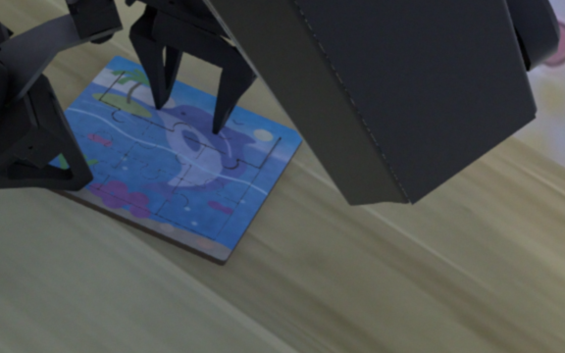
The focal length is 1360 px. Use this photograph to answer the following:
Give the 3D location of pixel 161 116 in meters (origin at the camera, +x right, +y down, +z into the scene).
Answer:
(-0.082, -0.041, 0.920)

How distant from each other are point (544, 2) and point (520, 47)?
0.93 inches

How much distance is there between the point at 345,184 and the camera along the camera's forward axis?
54.3 cm

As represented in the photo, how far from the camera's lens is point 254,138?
3.034 feet

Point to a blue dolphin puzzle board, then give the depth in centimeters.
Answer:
(217, 255), 83.3 centimeters

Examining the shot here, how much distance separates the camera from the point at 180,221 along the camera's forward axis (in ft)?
2.783

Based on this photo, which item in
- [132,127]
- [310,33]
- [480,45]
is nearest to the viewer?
[310,33]

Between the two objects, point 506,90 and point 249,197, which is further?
point 249,197

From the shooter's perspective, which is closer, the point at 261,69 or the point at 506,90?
the point at 261,69

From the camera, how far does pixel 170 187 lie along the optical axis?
86.9cm

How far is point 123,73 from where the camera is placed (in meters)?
0.948

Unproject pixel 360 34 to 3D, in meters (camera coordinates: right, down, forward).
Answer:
(0.025, -0.045, 0.431)

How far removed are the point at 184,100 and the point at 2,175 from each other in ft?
0.596

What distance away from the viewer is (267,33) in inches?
16.72

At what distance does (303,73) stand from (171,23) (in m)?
0.412

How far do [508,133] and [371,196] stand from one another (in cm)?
6.0

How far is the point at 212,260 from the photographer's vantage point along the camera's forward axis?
2.734ft

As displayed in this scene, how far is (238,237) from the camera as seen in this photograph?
849 mm
